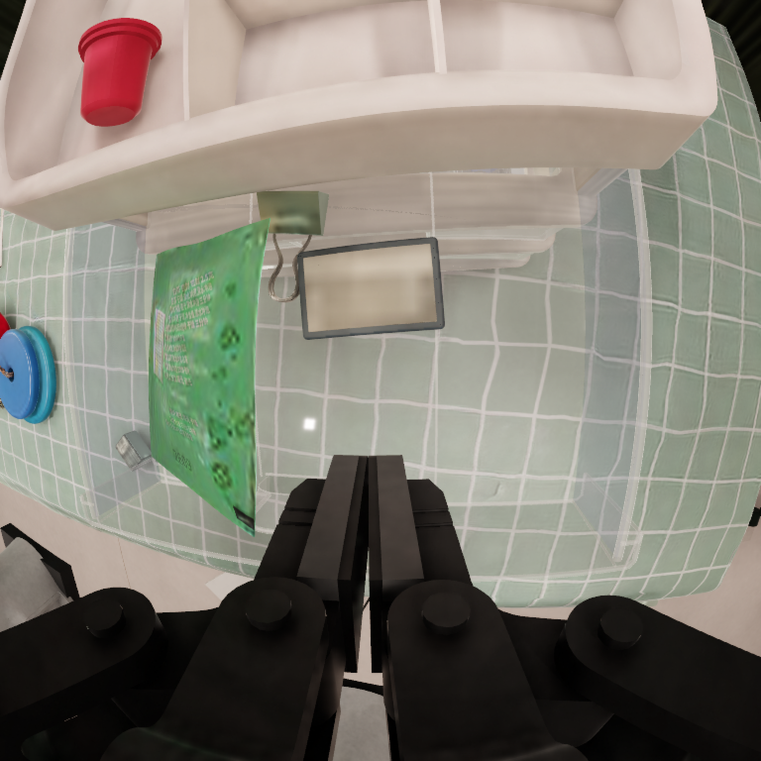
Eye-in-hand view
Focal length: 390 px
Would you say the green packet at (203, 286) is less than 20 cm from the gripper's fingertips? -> Yep
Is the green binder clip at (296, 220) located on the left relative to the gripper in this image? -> Yep
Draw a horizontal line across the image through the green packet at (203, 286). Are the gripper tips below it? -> Yep
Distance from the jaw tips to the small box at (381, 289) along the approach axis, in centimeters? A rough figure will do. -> 7 cm
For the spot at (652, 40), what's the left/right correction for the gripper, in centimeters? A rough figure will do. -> Right: 7 cm
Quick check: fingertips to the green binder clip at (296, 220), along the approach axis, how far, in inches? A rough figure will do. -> 3 in
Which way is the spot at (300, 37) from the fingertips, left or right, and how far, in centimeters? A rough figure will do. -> Left: 2 cm
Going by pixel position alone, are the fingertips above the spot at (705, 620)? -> Yep
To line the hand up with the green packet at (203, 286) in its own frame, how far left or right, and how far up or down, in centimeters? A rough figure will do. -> Left: 6 cm, then up: 4 cm
